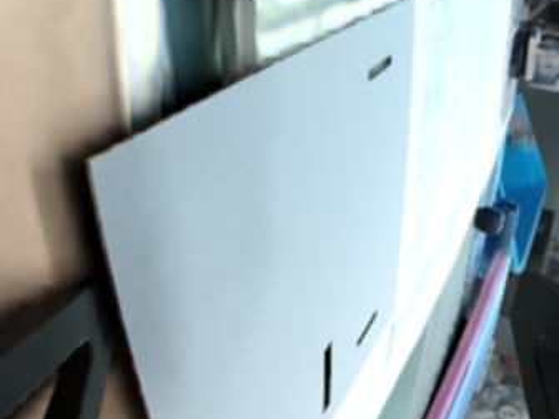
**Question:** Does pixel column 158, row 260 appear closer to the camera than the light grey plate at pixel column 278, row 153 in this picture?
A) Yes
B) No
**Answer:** A)

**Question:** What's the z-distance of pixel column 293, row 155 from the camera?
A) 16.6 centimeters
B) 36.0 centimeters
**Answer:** A)

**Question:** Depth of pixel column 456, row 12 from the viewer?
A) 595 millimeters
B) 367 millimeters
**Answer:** B)

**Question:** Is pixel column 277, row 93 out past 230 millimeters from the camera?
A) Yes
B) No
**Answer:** B)

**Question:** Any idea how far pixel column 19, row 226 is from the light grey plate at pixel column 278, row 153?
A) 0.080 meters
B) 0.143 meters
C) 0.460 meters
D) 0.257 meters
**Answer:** A)

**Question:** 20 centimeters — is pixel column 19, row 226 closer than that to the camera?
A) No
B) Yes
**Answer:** B)

